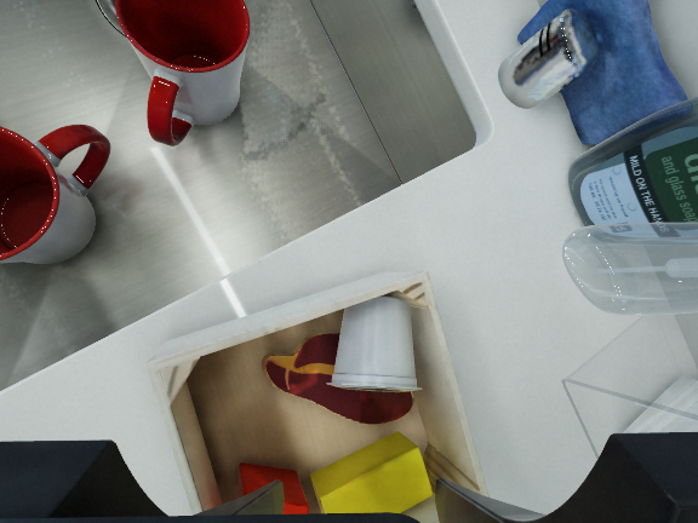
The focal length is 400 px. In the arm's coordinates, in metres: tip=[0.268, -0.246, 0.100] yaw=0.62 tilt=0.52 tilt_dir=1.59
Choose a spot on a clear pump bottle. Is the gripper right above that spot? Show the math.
Clear pump bottle: pixel (647, 269)
Spot straight below the gripper: (311, 415)
Error right in the picture ≈ 0.197 m
Error up in the picture ≈ 0.084 m
Picture right, in the arm's axes = (cos(yaw), sin(yaw)) = (cos(0.62), sin(0.62)) = (0.814, 0.581)
Picture up, in the arm's axes = (-sin(yaw), cos(yaw)) = (-0.581, 0.814)
Move = error right · picture right + error up · picture up = 0.197 · (0.814, 0.581) + 0.084 · (-0.581, 0.814) = (0.112, 0.183) m
Goal = tip + move = (0.268, -0.246) + (0.112, 0.183) = (0.380, -0.063) m
Distance to move = √(0.112² + 0.183²) = 0.215 m
Lined up (within 0.02 m)? 0.215 ≥ 0.02, so no
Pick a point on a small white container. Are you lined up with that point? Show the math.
Small white container: pixel (383, 326)
Spot straight below the gripper: (311, 415)
Error right in the picture ≈ 0.027 m
Error up in the picture ≈ 0.055 m
Picture right, in the arm's axes = (cos(yaw), sin(yaw)) = (cos(0.62), sin(0.62)) = (0.814, 0.581)
Picture up, in the arm's axes = (-sin(yaw), cos(yaw)) = (-0.581, 0.814)
Move = error right · picture right + error up · picture up = 0.027 · (0.814, 0.581) + 0.055 · (-0.581, 0.814) = (-0.010, 0.060) m
Goal = tip + move = (0.268, -0.246) + (-0.010, 0.060) = (0.258, -0.186) m
Distance to move = √((-0.010)² + 0.060²) = 0.061 m
Lined up (within 0.02 m)? 0.061 ≥ 0.02, so no
